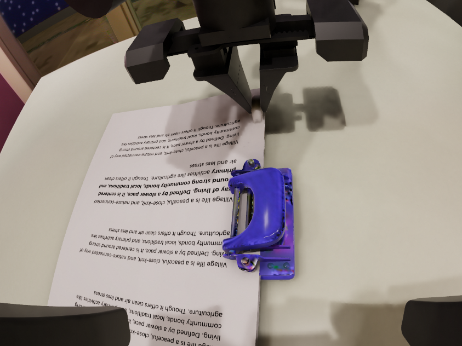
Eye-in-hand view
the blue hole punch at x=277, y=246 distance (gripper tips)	13 centimeters
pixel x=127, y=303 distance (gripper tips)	19 centimeters
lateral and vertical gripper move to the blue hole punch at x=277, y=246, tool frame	right by 2 centimeters / down by 1 centimeter
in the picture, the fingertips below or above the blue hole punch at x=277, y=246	below
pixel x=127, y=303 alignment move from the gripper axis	left by 10 centimeters / down by 7 centimeters
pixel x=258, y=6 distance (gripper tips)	17 centimeters
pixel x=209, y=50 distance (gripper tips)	18 centimeters
